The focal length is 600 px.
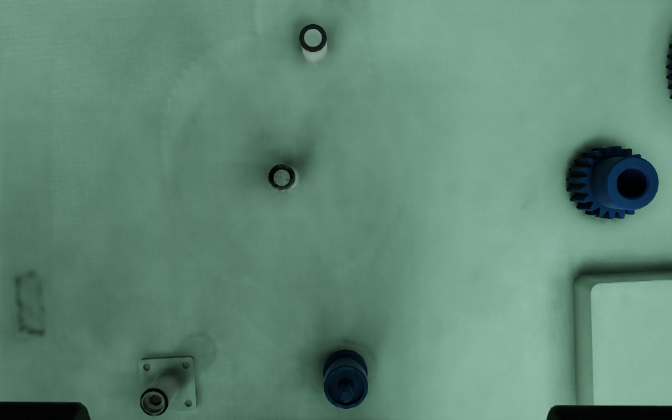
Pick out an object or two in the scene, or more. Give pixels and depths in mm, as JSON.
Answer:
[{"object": "small blue gear", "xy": [595, 186], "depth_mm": 176}]

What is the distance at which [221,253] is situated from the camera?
190mm

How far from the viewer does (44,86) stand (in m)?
0.187

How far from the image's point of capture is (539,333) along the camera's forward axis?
0.192 m

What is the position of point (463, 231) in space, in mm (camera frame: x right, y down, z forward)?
(40, 7, 190)

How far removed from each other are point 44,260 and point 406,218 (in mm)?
116

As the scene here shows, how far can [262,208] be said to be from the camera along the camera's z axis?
0.190 m

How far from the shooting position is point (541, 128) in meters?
0.188

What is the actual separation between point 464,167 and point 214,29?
0.089 meters

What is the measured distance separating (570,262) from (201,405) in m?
0.127

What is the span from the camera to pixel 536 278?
191 mm

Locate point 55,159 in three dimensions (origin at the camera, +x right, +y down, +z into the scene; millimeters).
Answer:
(-88, -16, 189)

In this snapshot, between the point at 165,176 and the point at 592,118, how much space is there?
0.136 metres

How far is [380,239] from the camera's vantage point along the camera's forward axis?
19.0 centimetres

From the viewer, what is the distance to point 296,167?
0.620 ft
